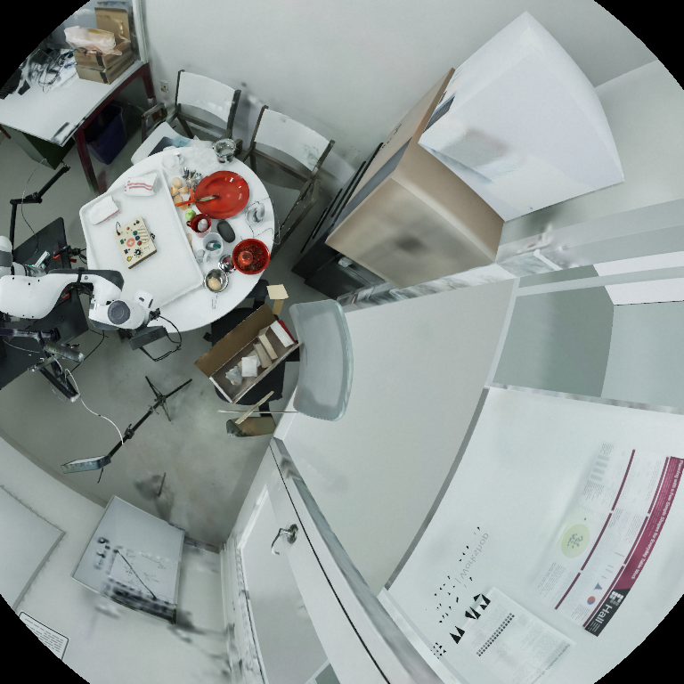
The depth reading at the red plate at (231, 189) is 115.3 cm.
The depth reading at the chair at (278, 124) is 125.6 cm.
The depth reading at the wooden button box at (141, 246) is 99.4 cm.
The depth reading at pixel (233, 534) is 172.3 cm.
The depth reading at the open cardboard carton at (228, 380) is 139.5 cm.
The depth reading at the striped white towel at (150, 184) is 96.2 cm.
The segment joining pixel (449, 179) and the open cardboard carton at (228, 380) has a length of 129.4 cm.
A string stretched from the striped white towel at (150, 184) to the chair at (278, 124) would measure 75.8 cm.
